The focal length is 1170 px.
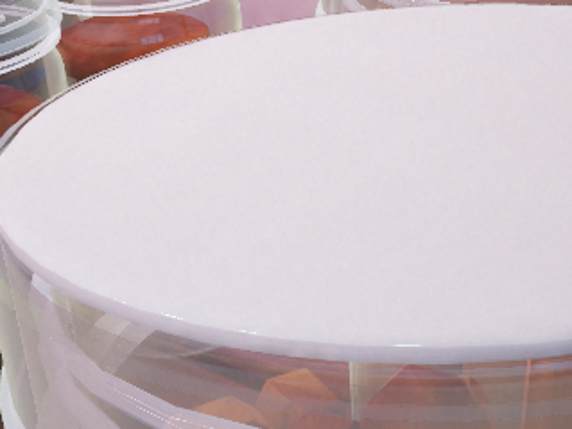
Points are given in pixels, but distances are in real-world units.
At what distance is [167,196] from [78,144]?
0.034 ft

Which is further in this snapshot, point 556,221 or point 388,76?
point 388,76

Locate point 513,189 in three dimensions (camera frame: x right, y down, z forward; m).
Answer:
(0.012, -0.001, 0.059)

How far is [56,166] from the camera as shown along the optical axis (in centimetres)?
6.7

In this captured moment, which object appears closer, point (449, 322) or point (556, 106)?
point (449, 322)

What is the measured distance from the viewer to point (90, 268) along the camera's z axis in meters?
0.06

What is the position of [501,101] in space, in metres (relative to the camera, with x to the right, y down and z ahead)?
(0.013, -0.007, 0.072)

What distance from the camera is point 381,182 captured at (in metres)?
0.06

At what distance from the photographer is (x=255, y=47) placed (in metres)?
0.09

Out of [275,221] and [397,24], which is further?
[397,24]

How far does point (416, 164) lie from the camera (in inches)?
2.51

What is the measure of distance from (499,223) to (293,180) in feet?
0.04

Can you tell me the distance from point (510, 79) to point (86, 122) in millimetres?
27

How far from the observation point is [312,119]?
71 mm

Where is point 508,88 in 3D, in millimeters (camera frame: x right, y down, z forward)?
(14, -8, 74)

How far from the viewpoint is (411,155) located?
0.07 meters

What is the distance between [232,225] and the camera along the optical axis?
5.8cm

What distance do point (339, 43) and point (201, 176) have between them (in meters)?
0.03

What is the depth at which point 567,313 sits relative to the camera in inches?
1.84
